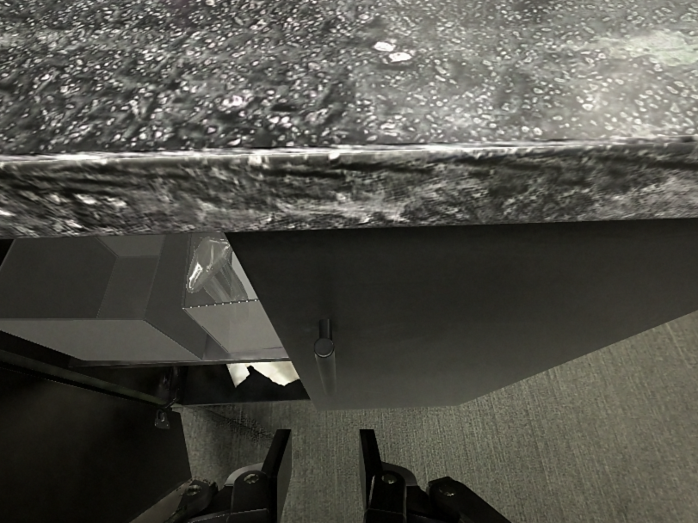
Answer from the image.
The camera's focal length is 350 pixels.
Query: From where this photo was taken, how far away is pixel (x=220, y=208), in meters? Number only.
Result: 0.107
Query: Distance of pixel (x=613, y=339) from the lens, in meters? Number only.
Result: 0.326
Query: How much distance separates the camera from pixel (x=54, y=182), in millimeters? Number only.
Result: 93
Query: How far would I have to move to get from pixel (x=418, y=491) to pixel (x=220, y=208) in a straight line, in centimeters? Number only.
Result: 11.8
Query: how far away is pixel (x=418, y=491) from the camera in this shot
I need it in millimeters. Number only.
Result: 126
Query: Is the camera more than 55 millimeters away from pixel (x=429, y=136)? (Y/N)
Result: Y
